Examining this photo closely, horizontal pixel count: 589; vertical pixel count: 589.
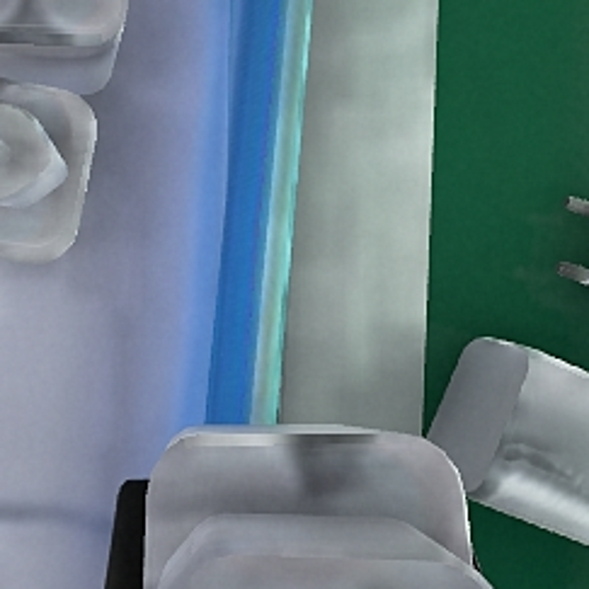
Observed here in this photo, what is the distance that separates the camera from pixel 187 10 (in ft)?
0.473

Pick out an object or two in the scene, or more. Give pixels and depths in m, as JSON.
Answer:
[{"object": "white charger", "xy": [258, 519], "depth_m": 0.075}]

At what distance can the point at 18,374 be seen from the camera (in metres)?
0.143

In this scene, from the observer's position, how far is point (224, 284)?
0.479 feet

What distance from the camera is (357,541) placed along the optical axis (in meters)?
0.066

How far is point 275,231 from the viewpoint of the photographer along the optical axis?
0.446ft

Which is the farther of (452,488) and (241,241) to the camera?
(241,241)

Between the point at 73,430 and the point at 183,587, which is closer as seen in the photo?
the point at 183,587

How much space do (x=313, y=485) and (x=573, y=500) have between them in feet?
0.354

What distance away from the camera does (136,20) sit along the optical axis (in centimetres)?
14.3

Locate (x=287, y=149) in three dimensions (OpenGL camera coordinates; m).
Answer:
(-0.002, 0.032, -0.135)

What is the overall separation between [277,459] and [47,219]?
54mm

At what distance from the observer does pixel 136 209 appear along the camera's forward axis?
0.480 ft

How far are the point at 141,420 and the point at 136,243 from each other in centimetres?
4.1

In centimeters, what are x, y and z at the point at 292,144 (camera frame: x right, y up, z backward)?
(-0.1, 3.4, -13.5)

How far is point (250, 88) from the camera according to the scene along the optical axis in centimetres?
14.1

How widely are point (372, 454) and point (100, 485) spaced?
0.297 feet

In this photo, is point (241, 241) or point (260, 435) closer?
point (260, 435)
